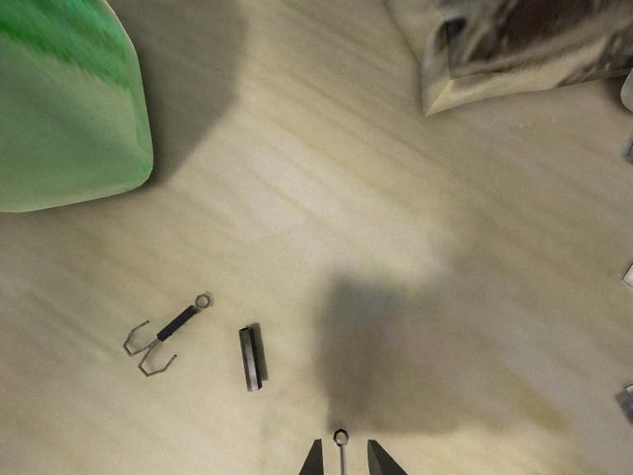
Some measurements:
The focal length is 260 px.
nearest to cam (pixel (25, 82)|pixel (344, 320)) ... Pixel (25, 82)
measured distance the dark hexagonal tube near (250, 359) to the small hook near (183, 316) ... 23 millimeters
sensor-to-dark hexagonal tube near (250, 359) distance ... 72 millimeters
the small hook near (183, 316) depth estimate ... 75 millimeters
